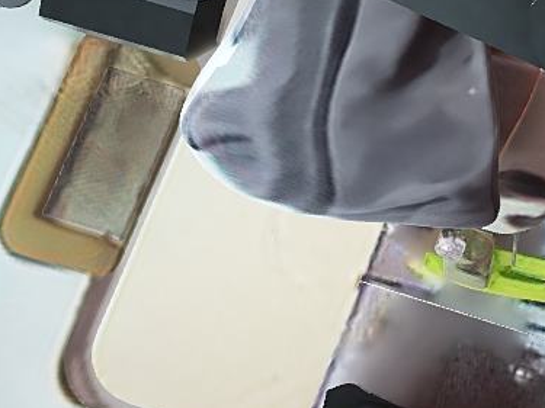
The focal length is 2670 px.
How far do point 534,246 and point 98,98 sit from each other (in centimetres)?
11.9

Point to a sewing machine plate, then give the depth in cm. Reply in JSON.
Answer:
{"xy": [509, 379], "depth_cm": 65.0}

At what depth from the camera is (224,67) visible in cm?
51.0

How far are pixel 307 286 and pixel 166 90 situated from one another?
66 mm

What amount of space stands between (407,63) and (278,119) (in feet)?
0.103

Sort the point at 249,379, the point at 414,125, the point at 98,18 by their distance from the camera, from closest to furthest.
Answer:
the point at 414,125 → the point at 98,18 → the point at 249,379

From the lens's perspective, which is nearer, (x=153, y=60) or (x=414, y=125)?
(x=414, y=125)

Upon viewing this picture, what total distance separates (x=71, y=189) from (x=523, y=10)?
348mm

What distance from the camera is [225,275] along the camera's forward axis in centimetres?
66.6

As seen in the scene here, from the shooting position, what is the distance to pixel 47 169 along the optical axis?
682 mm

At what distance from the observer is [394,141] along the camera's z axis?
507 mm

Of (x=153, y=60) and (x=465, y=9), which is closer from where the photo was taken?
(x=465, y=9)

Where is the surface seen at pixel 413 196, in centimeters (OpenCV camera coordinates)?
(2.7, -0.1, 51.6)

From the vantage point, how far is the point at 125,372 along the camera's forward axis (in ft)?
2.151

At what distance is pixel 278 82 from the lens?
503 millimetres

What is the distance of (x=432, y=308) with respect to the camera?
2.164ft

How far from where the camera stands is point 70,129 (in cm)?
68.6

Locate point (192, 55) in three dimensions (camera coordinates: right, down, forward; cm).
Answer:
(-1.8, -3.3, 58.8)
